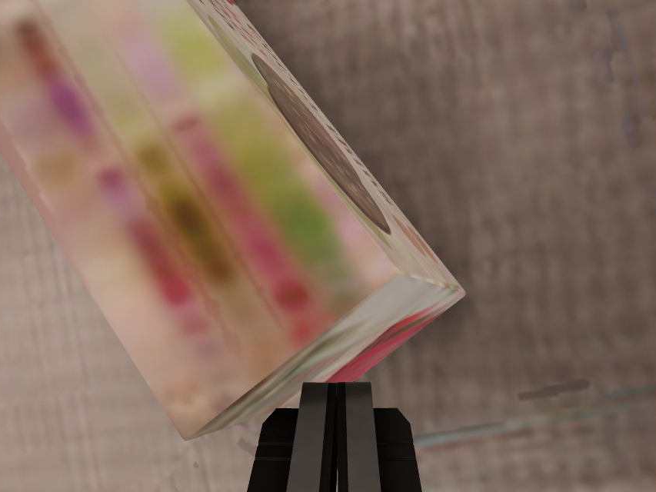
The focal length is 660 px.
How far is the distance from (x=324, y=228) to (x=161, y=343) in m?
0.037

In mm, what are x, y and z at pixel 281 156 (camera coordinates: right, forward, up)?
(-8, 120, 16)

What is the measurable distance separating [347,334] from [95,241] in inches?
2.04

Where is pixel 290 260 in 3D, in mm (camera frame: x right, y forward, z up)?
(-7, 117, -3)

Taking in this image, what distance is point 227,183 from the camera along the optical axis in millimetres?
122

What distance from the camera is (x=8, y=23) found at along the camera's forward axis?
0.457 feet

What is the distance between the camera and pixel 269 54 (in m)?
0.206

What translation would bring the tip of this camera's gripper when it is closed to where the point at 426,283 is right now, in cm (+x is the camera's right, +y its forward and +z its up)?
(1.9, 1.0, 3.1)

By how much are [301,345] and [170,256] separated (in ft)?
0.099

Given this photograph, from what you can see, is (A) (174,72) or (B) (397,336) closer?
(A) (174,72)

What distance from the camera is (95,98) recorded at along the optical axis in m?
0.132

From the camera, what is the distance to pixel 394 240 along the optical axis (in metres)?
0.140

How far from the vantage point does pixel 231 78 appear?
0.406 ft

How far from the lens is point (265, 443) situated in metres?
0.119

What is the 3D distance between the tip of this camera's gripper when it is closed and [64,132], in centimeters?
8.1

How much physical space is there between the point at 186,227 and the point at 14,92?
0.161 feet

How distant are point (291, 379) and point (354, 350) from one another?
2.6 centimetres

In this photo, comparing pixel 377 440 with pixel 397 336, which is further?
pixel 397 336

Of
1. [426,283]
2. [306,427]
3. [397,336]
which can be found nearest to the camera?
[306,427]

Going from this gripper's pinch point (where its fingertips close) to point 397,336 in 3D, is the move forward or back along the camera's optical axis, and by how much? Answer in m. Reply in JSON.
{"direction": "forward", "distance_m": 0.055}

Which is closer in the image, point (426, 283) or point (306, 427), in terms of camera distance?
point (306, 427)

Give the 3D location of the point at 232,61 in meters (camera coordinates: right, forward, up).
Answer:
(-0.018, 0.124, 0.034)

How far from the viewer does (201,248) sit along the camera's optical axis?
0.401 feet

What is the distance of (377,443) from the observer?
0.388 ft

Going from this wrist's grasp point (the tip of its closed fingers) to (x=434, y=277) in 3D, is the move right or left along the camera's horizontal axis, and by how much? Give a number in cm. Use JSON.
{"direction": "right", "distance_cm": 2.4}

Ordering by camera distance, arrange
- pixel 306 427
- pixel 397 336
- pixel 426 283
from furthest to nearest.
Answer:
pixel 397 336
pixel 426 283
pixel 306 427
